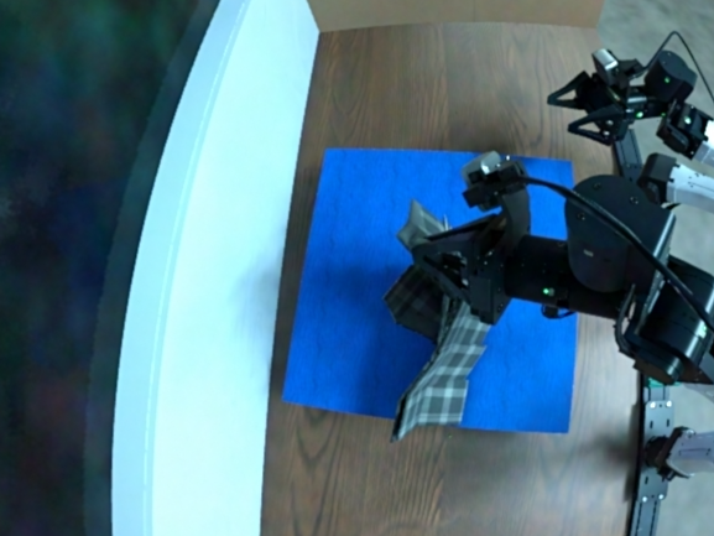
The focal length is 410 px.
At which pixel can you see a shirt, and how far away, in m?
(428, 402), 0.586 m

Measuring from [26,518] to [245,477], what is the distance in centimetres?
44.8

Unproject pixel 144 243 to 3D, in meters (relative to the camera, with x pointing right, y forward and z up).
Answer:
(-0.296, 0.518, 0.034)

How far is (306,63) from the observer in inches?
38.71

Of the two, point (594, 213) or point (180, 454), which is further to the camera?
point (180, 454)

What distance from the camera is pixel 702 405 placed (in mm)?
1163

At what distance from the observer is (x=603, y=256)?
215 mm

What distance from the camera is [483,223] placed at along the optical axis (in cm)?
34.9

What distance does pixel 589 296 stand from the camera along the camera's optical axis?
275mm

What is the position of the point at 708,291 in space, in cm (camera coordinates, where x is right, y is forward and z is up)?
(25.1, 21.7, -1.8)

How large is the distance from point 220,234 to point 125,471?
38.5 centimetres

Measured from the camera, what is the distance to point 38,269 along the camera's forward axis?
0.349 meters

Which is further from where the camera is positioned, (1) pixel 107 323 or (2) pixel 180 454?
(2) pixel 180 454

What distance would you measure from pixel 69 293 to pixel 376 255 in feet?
1.630

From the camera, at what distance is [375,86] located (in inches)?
38.07

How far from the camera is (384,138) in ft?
3.008

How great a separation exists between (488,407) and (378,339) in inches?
8.53

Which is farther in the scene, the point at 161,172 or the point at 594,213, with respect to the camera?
the point at 161,172
